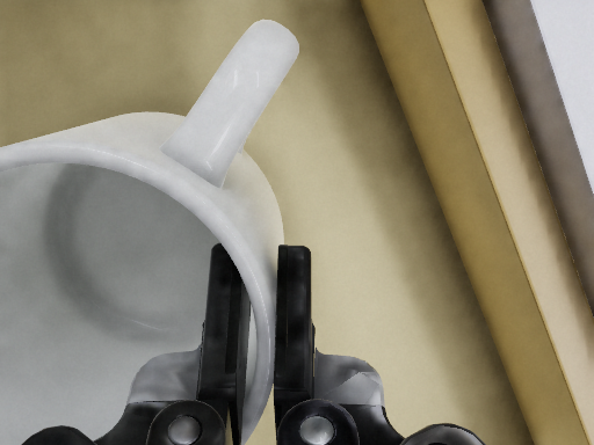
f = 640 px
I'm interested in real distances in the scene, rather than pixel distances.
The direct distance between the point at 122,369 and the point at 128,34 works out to 11 cm.
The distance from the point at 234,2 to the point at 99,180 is 7 cm.
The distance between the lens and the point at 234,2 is 21 cm.
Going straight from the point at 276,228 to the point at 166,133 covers 4 cm.
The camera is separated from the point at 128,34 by 21 cm.
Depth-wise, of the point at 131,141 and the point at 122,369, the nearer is the point at 131,141.
